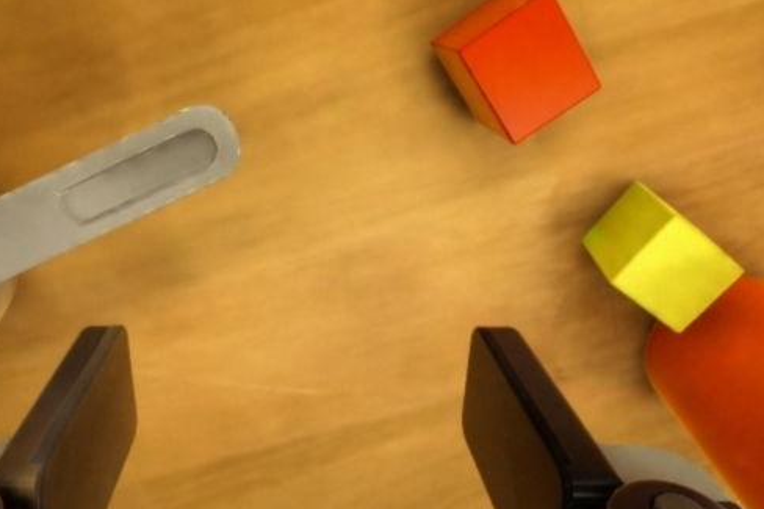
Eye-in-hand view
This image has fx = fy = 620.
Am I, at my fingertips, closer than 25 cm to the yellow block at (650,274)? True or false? True
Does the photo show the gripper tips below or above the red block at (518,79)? Below
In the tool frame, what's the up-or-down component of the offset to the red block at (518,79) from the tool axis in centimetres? 4.0 cm up
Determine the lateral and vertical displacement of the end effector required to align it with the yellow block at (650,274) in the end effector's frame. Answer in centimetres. 11.4 cm to the right and 2.2 cm down
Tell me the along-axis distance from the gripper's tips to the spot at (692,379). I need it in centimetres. 8.4 cm
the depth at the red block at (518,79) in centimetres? 17.0 cm
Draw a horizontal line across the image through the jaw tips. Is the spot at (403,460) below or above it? Below
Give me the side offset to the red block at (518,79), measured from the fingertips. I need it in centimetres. 6.1 cm to the right
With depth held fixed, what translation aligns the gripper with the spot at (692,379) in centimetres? 13.5 cm to the right and 5.9 cm down
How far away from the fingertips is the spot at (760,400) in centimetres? 15.6 cm
